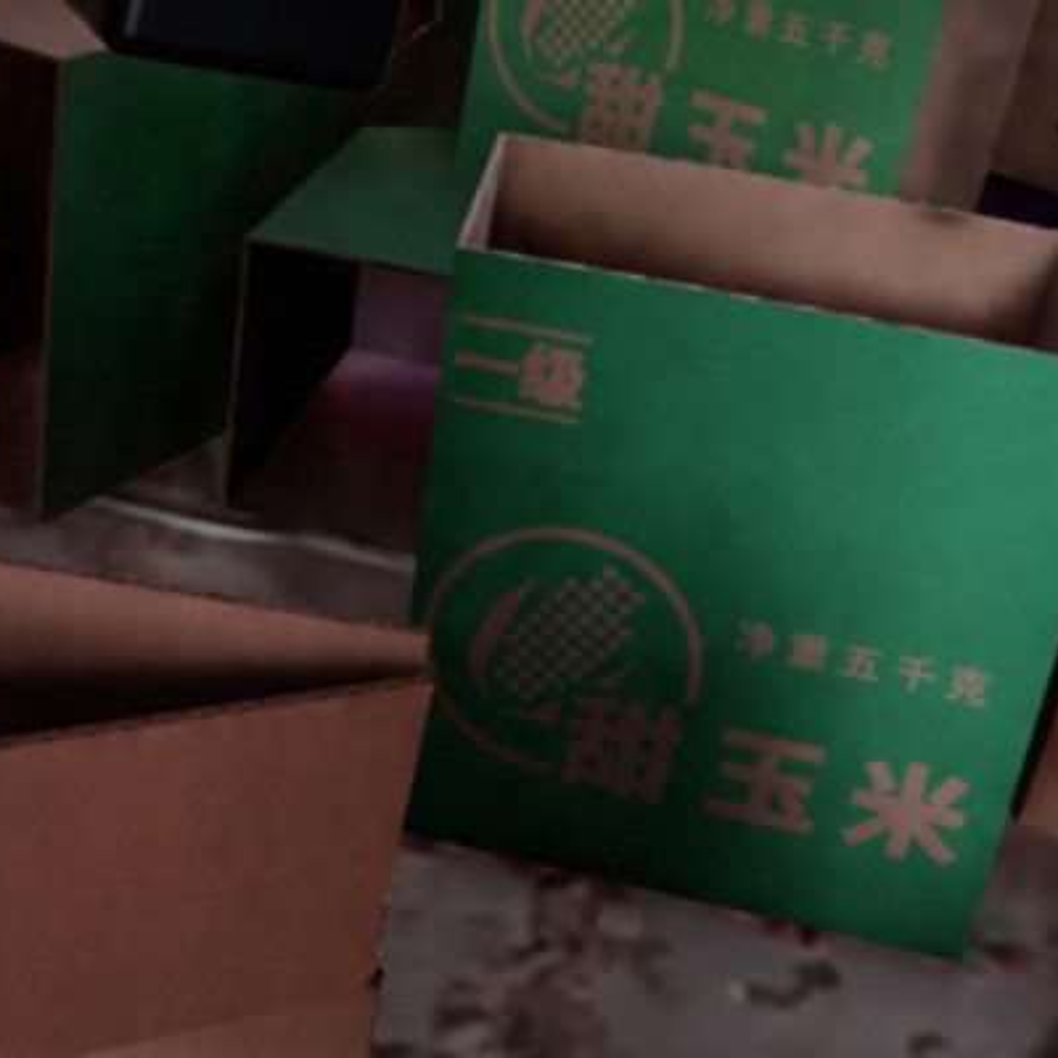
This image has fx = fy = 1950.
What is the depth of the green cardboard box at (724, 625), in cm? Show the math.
Actual size ≈ 31.6 cm
Opposite edges: (662, 893), (828, 188)
Apparent size = sqrt((828 - 662)^2 + (893 - 188)^2) = 724 px
Distance = focal length * actual size / apparent size = 1950 * 31.6 / 724 = 85.1 cm
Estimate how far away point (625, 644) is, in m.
0.79
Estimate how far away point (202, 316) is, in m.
1.13
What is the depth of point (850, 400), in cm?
72.8
